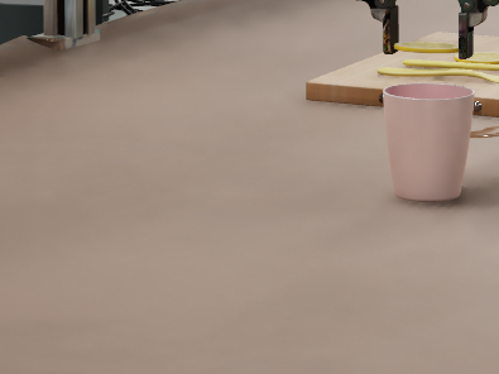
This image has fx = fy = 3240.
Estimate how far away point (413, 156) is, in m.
2.61
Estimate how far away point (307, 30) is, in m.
3.47
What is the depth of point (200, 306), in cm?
227.8
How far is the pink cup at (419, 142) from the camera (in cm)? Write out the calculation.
Real span ≈ 6.6 cm
Endpoints: (386, 142), (468, 142)
Span in the image = 468 − 386 = 82 px
Depth = focal length × real span / span in the image = 3240 × 6.6 / 82 = 260.8 cm
